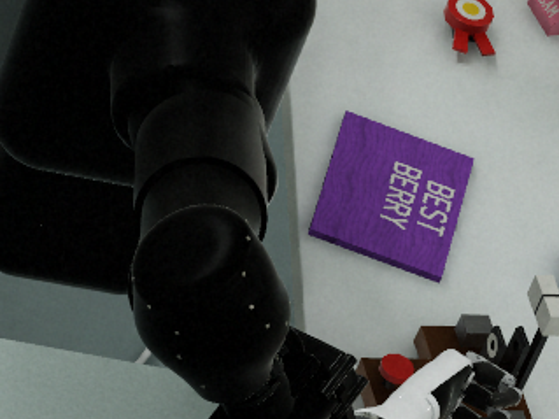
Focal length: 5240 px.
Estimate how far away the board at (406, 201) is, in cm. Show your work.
Physical span ≈ 11.3 cm
Endpoints: (326, 172), (457, 220)
Span in the image = √((457 - 326)² + (220 - 172)²) = 140 px
Distance from the camera = focal length × physical span / span in the image = 5240 × 11.3 / 140 = 422.9 cm
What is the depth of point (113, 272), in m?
3.90
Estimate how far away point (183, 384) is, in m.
4.50
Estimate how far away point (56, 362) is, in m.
4.46
